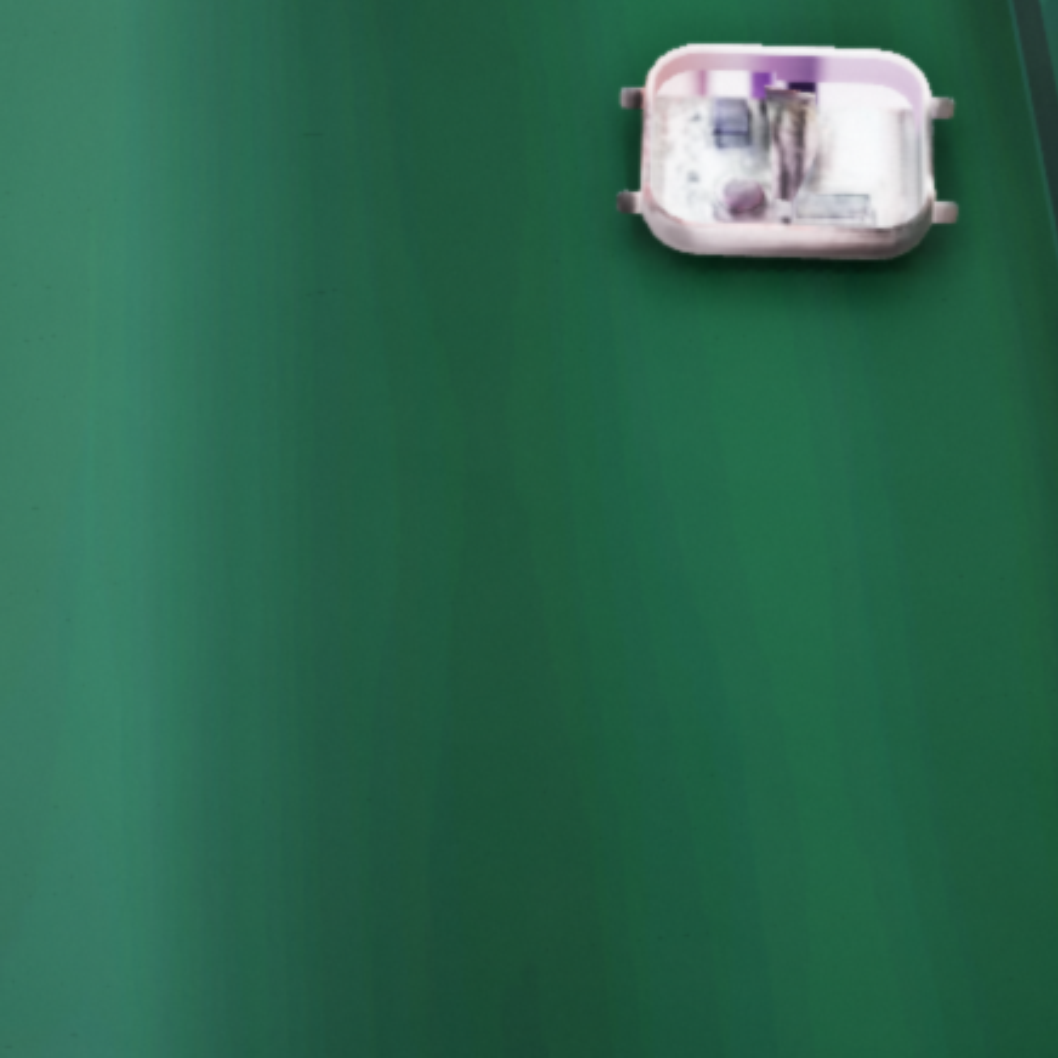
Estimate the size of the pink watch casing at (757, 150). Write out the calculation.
True span ≈ 4.6 cm
Opposite edges: (641, 147), (933, 156)
Span in pixels = √((933 − 641)² + (156 − 147)²) = 292 px
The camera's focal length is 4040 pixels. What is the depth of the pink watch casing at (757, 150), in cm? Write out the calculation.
Depth = focal length × true span / span in pixels = 4040 × 4.6 / 292 = 63.6 cm
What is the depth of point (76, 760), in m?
0.567
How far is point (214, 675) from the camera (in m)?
0.577
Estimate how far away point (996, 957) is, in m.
0.554
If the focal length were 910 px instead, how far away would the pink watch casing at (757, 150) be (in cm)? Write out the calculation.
Depth = focal length × true span / span in pixels = 910 × 4.6 / 292 = 14.3 cm
